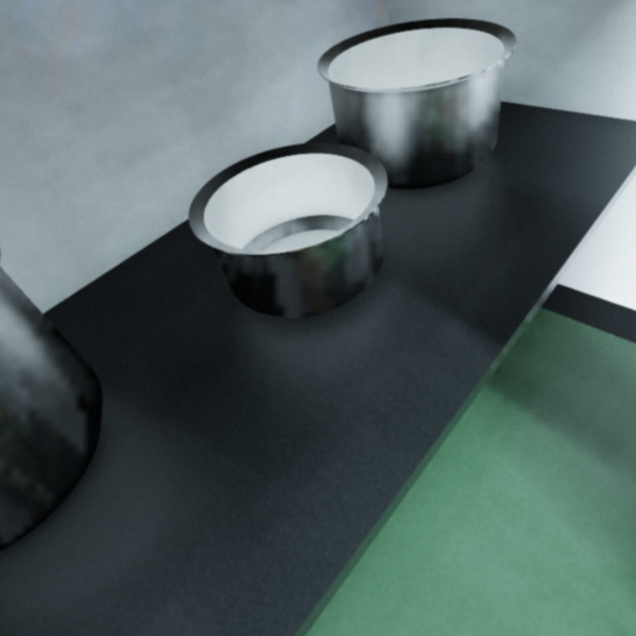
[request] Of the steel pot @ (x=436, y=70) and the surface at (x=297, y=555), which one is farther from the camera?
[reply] The farther one is the steel pot @ (x=436, y=70).
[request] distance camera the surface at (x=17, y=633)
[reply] The surface at (x=17, y=633) sits about 345 mm away.
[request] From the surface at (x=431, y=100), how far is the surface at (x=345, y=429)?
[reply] Around 404 mm.
